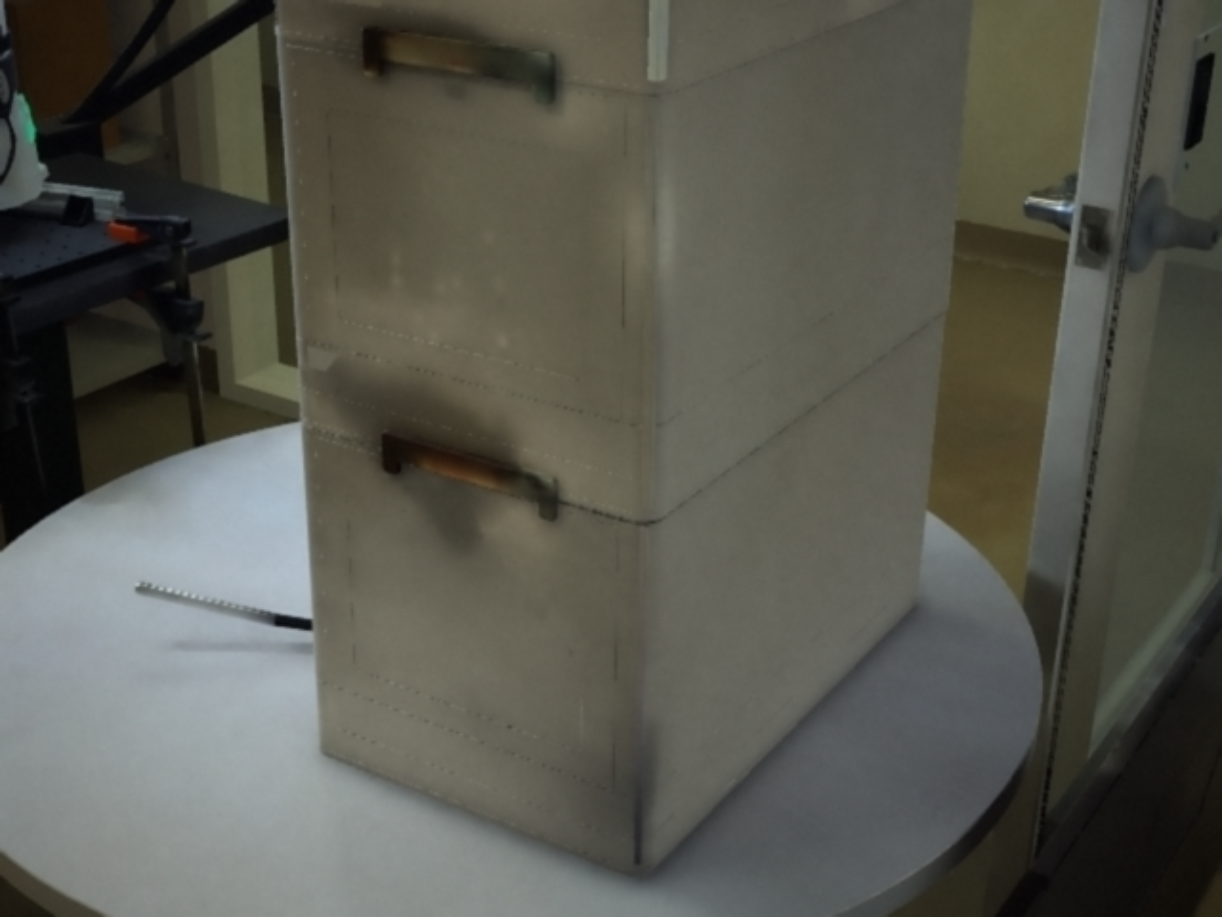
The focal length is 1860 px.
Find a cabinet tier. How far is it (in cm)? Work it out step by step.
Pixel: (422, 264)
Opposite edges: (628, 93), (648, 521)
Apparent size = √((648 - 628)² + (521 - 93)²) = 428 px
Physical size ≈ 26.2 cm
Depth = focal length · physical size / apparent size = 1860 · 26.2 / 428 = 113.9 cm
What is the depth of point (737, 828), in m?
1.32
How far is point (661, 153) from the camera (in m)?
1.05
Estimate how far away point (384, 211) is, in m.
1.17
